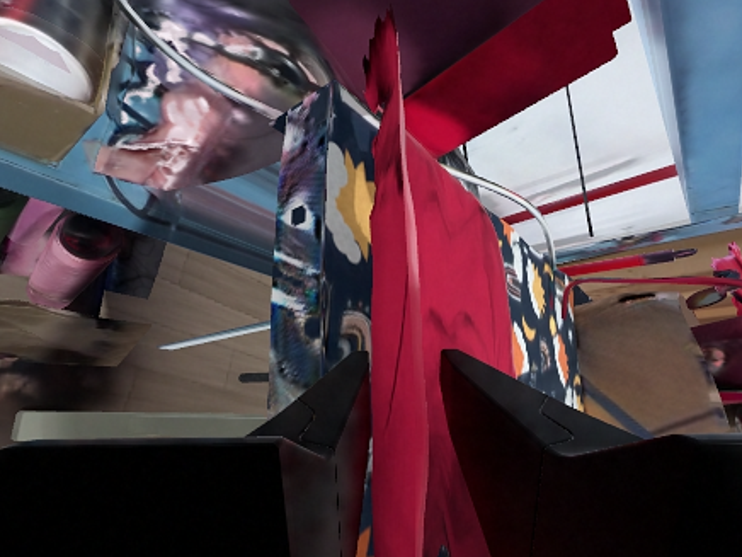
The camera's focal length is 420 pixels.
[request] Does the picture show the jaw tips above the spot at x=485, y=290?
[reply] No.
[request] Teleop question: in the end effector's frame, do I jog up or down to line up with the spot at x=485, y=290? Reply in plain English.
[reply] In the gripper's frame, the vertical direction toward the spot at x=485, y=290 is down.
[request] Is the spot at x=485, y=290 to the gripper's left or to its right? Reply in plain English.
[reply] Going by the photo, right.
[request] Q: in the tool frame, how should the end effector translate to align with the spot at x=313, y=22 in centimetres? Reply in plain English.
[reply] Roughly 4.6 centimeters to the left and 13.8 centimeters up.
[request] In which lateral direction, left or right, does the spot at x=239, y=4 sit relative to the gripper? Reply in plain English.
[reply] Left, as far as I can tell.
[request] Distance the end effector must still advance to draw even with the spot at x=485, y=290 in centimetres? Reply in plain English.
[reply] Close to 11.9 centimeters.
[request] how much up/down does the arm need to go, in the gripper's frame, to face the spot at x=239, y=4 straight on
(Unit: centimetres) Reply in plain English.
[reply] Jog 15.0 centimeters up.
